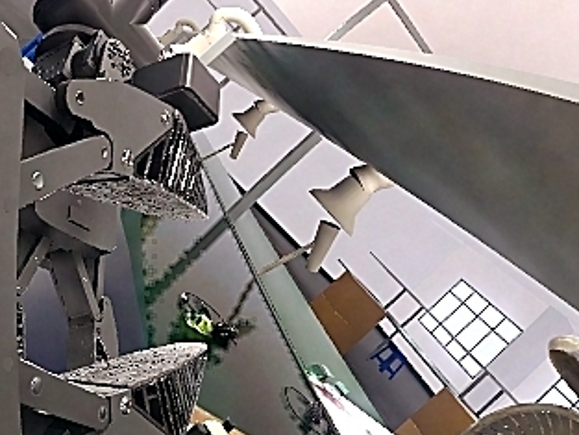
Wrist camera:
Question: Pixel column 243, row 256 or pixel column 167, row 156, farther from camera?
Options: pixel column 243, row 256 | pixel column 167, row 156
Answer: pixel column 243, row 256

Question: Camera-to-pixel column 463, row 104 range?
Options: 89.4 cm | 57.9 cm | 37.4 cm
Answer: 57.9 cm

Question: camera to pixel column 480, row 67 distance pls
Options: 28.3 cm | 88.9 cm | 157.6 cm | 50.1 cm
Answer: 50.1 cm

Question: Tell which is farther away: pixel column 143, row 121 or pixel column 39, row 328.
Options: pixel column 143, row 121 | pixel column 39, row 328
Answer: pixel column 39, row 328

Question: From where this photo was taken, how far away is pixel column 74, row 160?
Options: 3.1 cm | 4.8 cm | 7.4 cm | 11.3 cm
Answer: 11.3 cm

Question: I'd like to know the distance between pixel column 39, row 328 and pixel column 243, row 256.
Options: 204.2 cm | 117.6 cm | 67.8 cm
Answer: 117.6 cm

